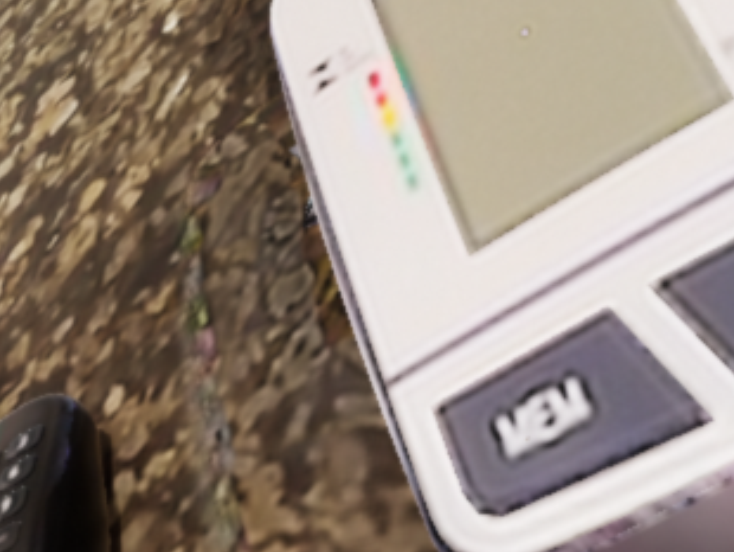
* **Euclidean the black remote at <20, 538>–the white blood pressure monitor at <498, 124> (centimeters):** 12.2
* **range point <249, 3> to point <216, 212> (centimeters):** 7.7
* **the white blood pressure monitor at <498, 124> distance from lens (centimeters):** 20.3
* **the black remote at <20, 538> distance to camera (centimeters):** 24.4
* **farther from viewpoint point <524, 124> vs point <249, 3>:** point <249, 3>
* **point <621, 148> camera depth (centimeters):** 18.9
